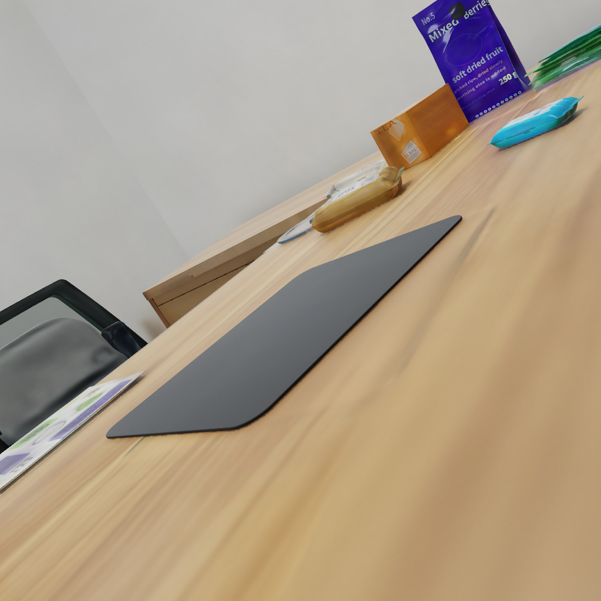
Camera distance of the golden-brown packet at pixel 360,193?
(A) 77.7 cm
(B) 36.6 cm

A

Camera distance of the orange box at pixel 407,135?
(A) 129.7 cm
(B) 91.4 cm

B

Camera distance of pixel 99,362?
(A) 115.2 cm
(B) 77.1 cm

A

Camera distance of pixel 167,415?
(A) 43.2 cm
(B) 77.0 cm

A

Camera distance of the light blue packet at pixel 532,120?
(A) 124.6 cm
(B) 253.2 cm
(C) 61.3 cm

C

